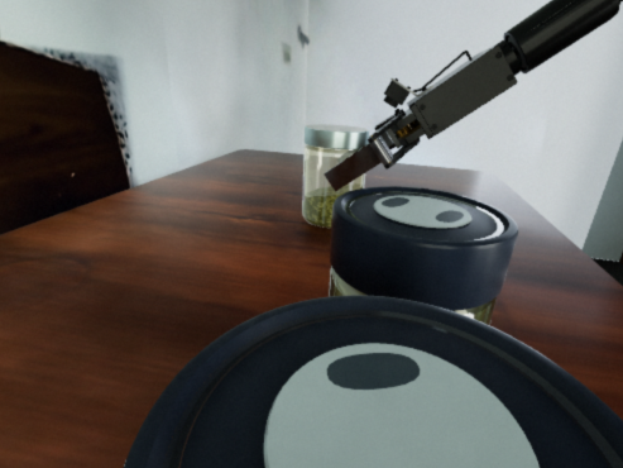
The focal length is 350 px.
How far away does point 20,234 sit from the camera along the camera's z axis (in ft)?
1.258

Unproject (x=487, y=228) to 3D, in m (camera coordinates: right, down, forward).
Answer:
(0.077, -0.003, 0.150)

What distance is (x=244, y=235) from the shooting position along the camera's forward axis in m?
0.402

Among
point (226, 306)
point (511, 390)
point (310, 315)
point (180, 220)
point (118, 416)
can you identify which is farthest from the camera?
point (180, 220)

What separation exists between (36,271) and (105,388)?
17.6 cm

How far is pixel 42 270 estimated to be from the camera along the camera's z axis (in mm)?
317

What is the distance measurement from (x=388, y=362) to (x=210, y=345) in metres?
0.039

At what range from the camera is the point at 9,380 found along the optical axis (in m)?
0.204

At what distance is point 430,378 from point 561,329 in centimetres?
25.5

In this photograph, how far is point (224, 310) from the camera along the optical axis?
0.270m

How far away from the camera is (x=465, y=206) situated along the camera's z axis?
17.8cm

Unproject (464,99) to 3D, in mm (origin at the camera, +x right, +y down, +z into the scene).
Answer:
(150, -131, 339)

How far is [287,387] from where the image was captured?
6.8cm

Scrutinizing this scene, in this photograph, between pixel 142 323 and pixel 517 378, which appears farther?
pixel 142 323

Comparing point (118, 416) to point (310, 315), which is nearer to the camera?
point (310, 315)

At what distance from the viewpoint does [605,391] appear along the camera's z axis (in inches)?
8.00

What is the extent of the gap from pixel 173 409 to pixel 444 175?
764 millimetres

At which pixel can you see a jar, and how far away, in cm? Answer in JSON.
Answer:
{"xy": [598, 440], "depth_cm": 6.0}
